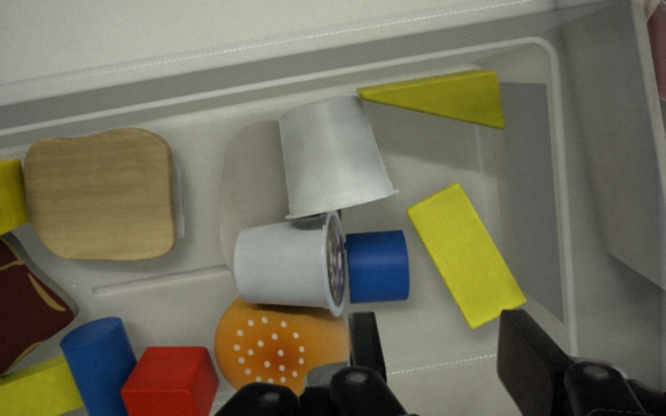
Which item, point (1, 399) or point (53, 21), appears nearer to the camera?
point (53, 21)

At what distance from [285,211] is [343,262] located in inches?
1.51

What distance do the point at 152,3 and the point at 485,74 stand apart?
0.15 m

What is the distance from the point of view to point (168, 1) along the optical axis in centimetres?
25.4

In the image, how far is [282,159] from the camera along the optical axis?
26.7 cm

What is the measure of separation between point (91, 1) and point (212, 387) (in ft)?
0.64

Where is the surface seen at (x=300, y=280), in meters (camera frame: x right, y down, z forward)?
(-0.014, 0.031, 0.237)

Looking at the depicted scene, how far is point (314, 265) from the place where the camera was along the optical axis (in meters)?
0.23

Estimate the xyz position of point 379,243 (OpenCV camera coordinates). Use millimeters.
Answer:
(23, 17, 270)

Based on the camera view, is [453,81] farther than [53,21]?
No

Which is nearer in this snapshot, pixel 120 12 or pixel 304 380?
pixel 304 380

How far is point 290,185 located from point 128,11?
113 mm

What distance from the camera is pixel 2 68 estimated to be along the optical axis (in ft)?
0.85

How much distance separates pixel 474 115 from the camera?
0.23 m

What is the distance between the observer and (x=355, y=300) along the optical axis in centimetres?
27.2

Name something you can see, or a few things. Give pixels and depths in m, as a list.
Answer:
- yellow toy block [453,239]: 0.269 m
- coffee pod [288,276]: 0.238 m
- short blue toy cylinder [375,270]: 0.265 m

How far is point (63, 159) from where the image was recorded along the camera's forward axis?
0.26m

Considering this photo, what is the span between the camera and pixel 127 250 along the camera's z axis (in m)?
0.27
